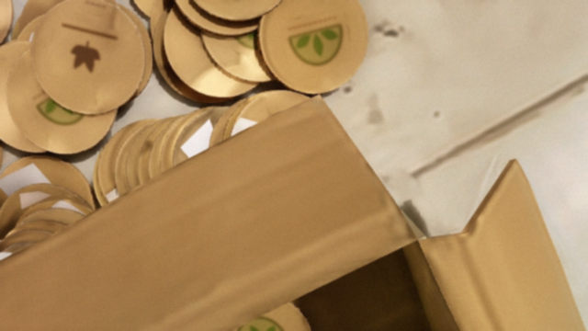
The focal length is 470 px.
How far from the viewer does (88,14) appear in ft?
0.735

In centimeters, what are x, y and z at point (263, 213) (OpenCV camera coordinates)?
(-1.1, 1.7, 16.2)

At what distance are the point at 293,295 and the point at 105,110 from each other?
0.140 metres

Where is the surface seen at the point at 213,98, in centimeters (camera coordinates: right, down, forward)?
(-4.1, -3.4, 24.1)

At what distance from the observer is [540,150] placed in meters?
0.246

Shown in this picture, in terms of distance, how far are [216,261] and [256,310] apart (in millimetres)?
21

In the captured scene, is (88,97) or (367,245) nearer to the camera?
(367,245)

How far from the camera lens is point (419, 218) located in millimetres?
253

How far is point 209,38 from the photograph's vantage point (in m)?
0.227

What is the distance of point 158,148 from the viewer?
0.229 meters

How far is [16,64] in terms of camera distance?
0.231 m

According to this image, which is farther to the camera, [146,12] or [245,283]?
[146,12]

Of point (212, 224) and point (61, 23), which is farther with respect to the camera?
point (61, 23)

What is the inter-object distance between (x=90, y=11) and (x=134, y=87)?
41mm

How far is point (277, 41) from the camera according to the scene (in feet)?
0.737

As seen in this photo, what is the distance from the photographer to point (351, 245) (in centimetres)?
15.0

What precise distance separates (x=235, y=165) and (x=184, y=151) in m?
0.061
